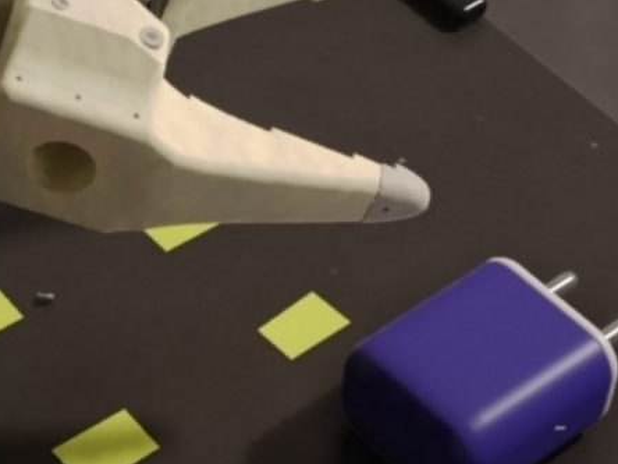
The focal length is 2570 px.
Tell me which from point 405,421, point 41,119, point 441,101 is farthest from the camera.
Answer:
point 441,101

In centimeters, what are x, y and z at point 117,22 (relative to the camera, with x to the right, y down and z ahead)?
(-4.0, -4.4, 53.8)

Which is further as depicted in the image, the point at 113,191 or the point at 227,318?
the point at 227,318

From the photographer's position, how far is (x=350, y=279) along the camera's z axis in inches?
24.91

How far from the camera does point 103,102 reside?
532 mm

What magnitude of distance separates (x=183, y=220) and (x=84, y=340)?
72mm

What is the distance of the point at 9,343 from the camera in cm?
60.8

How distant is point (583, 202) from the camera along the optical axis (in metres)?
0.659

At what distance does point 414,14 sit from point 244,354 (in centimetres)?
13.5

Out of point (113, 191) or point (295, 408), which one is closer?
point (113, 191)

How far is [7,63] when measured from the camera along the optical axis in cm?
53.0

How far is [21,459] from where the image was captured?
585 mm

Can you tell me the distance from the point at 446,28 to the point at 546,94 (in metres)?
0.035

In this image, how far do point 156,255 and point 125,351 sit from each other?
3.2 centimetres

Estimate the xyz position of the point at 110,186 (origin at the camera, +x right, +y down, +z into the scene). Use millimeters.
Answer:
(-42, -10, 540)

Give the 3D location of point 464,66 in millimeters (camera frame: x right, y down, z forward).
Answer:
(42, -45, 691)

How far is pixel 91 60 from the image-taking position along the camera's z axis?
1.752 feet

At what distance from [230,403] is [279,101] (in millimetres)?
105

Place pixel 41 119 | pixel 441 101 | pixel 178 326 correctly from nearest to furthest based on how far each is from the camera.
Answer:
pixel 41 119
pixel 178 326
pixel 441 101

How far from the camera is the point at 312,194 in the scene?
556 millimetres

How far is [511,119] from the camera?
67.8 centimetres

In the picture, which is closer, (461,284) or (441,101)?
(461,284)
